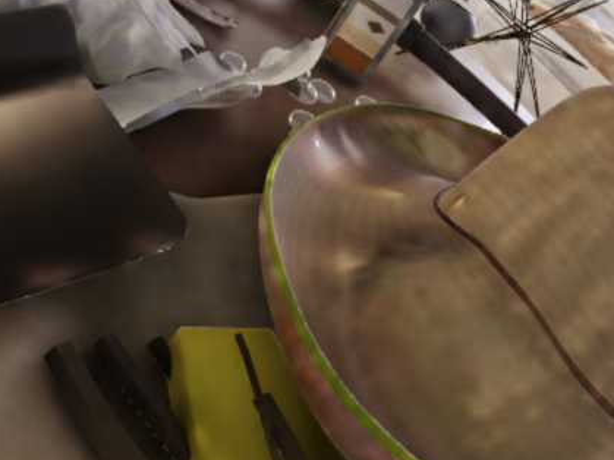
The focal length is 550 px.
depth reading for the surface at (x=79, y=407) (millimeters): 113
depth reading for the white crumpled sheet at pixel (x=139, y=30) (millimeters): 207
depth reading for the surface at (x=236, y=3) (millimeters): 372
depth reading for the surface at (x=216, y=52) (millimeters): 296
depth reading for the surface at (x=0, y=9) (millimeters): 165
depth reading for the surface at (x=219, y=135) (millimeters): 238
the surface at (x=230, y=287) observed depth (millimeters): 177
